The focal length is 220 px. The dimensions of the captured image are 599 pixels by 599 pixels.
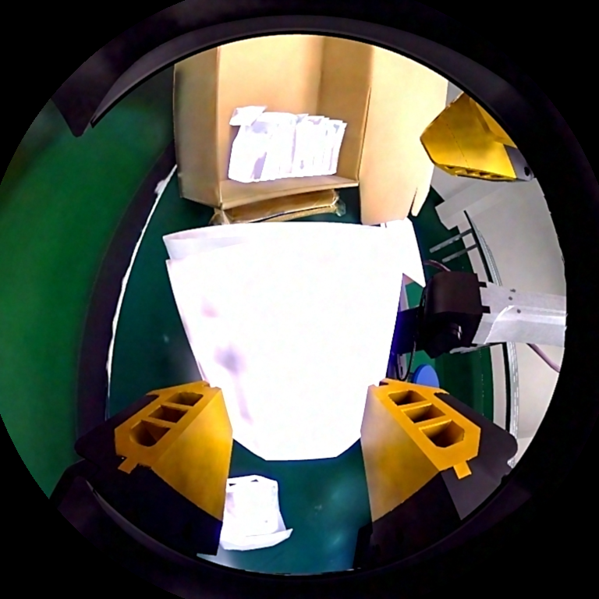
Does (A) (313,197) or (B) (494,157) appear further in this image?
(A) (313,197)

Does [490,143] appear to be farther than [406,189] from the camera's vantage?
No

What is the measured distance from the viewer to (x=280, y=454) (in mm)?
77

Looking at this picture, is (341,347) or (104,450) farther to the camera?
(341,347)

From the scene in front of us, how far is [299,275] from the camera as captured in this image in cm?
6.3

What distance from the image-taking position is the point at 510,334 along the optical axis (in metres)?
0.166

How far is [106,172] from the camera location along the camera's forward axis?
17.6 cm

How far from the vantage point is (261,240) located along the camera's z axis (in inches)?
2.44

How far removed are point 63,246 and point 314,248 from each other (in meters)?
0.273

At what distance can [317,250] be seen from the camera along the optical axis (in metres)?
0.062

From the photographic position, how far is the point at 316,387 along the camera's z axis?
0.068 m

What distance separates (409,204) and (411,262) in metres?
0.735

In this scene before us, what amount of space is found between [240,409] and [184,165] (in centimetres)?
24.2

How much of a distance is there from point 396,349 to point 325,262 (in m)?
0.263

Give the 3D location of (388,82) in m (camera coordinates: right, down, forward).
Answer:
(0.153, -0.371, 0.223)

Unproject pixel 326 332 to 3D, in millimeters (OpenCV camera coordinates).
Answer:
(8, 10, 65)

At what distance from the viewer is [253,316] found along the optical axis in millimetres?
64
